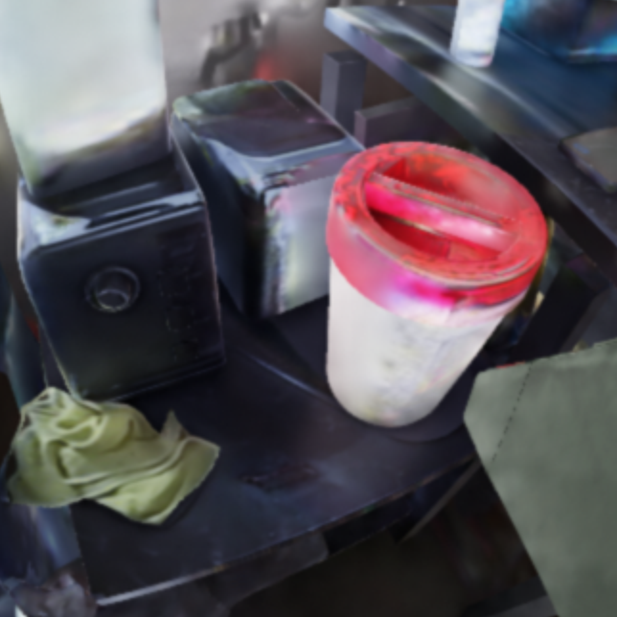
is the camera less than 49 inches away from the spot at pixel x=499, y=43 Yes.
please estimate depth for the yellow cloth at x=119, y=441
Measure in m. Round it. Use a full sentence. The yellow cloth at x=119, y=441 sits 0.43 meters from the camera.
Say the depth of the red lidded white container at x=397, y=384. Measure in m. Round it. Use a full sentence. The range from the camera to the red lidded white container at x=397, y=384 is 0.43 meters.
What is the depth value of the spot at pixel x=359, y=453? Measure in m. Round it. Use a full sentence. In this image, the depth of the spot at pixel x=359, y=453 is roughly 0.49 meters.
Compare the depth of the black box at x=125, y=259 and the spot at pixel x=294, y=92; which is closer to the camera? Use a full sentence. Comparing how far the black box at x=125, y=259 and the spot at pixel x=294, y=92 are from the camera, the nearer is the black box at x=125, y=259.
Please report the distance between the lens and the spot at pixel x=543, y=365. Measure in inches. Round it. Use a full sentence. The spot at pixel x=543, y=365 lies at roughly 3 inches from the camera.
